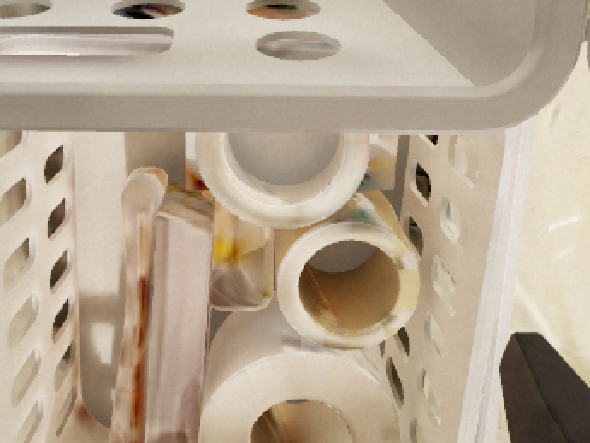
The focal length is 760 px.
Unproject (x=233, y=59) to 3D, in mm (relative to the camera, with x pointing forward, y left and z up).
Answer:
(122, 10, 26)

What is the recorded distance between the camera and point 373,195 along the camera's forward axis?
231 millimetres

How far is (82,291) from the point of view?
25.3cm

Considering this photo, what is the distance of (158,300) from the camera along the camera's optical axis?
218mm

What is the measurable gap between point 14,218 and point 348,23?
10.2 centimetres

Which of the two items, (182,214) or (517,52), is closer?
(517,52)

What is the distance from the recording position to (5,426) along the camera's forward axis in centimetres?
19.4

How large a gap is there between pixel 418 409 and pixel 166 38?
0.131 m

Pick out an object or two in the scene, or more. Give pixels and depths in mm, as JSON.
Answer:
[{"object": "narrow packets", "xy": [151, 402], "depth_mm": 231}, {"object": "white perforated basket", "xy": [406, 23], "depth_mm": 140}, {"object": "large white roll", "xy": [238, 431], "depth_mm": 225}, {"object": "small beige tape roll", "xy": [380, 289], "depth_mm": 229}]

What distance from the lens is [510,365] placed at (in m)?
0.122

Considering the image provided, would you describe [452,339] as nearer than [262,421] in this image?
Yes

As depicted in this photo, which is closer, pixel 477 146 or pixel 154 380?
pixel 477 146

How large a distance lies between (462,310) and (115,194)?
0.116 meters

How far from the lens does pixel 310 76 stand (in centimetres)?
11.6

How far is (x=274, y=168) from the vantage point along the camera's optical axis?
220mm

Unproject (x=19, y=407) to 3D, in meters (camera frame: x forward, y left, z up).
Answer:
(0.203, 0.075, -0.051)

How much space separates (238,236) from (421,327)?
60mm

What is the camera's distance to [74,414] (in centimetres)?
25.9
